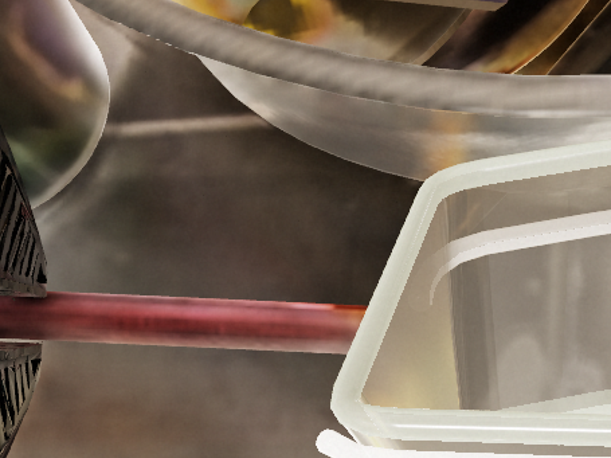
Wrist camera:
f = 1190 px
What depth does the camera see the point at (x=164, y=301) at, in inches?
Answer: The camera is 8 in from the point at (x=164, y=301).
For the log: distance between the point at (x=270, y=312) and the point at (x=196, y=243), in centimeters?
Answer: Looks like 7 cm.
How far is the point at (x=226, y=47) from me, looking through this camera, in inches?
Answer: Close to 6 in.
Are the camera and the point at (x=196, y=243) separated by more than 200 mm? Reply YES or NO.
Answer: YES
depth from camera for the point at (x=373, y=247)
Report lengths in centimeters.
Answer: It's roughly 25 cm from the lens.
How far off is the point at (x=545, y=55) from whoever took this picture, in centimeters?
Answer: 25 cm.
